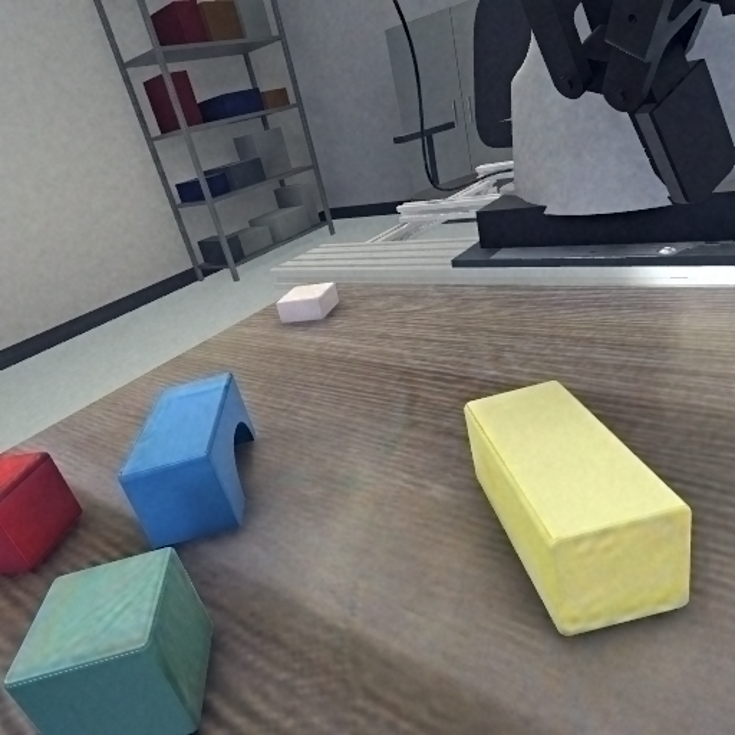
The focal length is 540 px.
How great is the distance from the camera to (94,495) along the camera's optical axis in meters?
0.218

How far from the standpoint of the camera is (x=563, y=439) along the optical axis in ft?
0.442

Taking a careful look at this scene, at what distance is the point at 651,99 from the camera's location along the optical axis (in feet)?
0.517

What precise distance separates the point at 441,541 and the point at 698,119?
0.147 m

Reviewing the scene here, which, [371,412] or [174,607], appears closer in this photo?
[174,607]

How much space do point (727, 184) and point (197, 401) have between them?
11.93 inches

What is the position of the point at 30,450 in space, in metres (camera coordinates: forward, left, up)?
(0.270, 0.168, -0.041)

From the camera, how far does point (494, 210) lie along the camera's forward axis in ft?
1.222

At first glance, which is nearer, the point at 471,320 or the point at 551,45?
the point at 551,45

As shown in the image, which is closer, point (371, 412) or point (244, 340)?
point (371, 412)

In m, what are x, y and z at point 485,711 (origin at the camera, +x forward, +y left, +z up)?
(0.111, -0.024, -0.070)

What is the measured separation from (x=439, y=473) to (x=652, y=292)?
165mm

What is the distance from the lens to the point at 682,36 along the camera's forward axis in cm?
15.2

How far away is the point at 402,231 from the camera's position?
64.3 cm

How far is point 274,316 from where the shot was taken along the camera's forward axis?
0.372 meters

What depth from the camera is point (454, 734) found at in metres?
0.108

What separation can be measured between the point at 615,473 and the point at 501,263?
26.8 centimetres

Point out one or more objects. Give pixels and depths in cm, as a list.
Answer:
- green cube (99,672): 10.8 cm
- yellow rectangular block (567,527): 10.9 cm
- cream block (322,300): 34.2 cm
